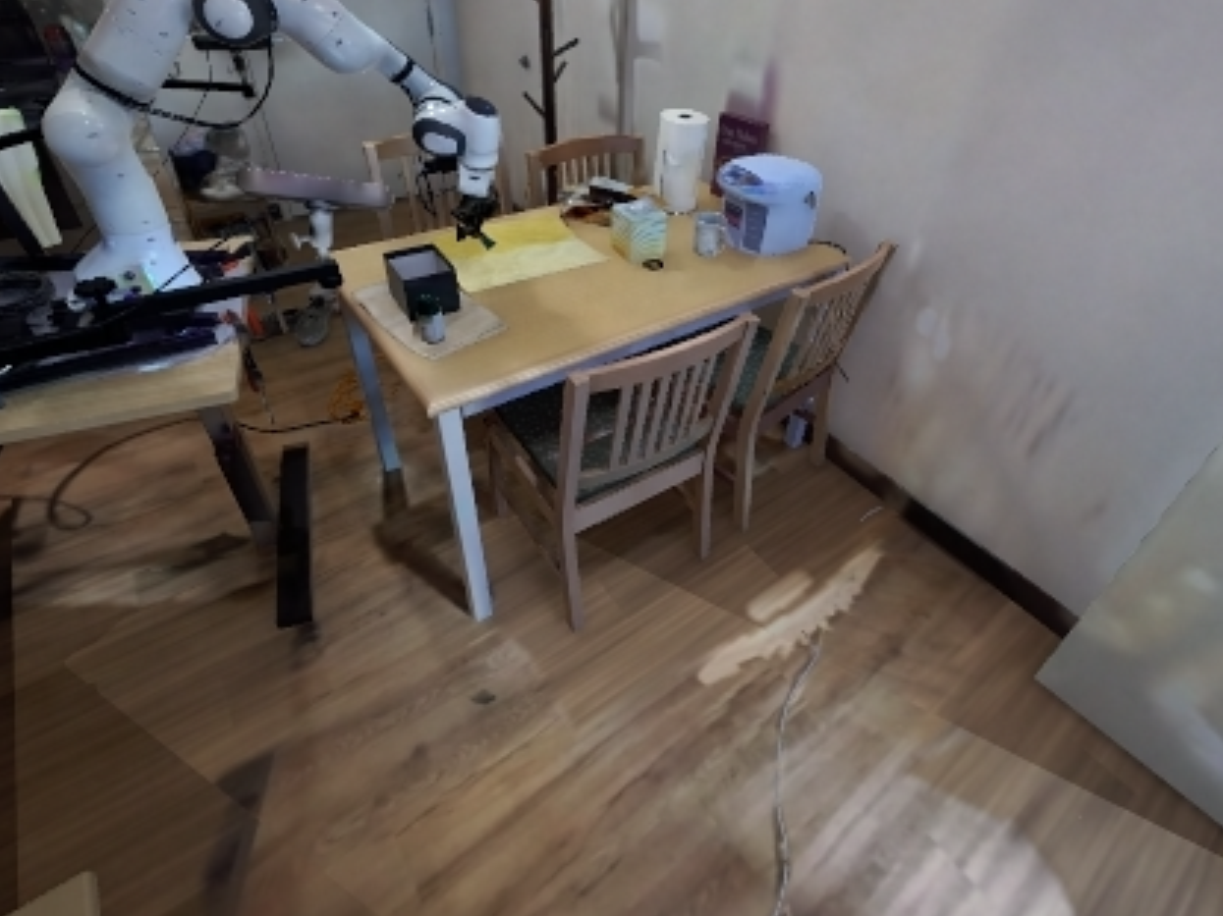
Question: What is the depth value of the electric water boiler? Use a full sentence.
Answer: From where the picture was taken, the electric water boiler is about 1.8 m away.

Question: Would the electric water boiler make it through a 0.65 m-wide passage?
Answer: yes

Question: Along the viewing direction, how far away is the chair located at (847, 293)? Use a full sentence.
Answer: The picture puts the chair located at (847, 293) at a depth of 1.7 m.

